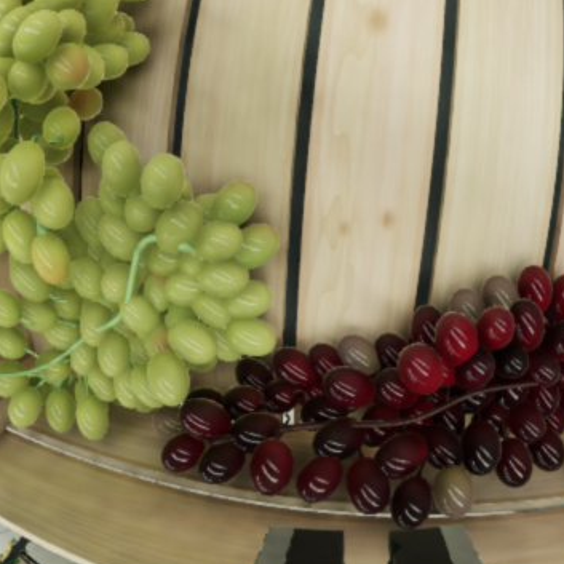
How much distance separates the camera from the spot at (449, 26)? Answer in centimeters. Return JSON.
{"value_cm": 16.6}
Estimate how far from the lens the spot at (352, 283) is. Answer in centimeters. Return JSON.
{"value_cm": 20.5}
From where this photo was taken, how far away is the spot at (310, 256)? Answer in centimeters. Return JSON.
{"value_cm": 20.6}
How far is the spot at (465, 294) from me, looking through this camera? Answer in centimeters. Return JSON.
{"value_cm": 17.8}
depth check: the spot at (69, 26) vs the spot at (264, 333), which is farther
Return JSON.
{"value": "spot at (264, 333)"}
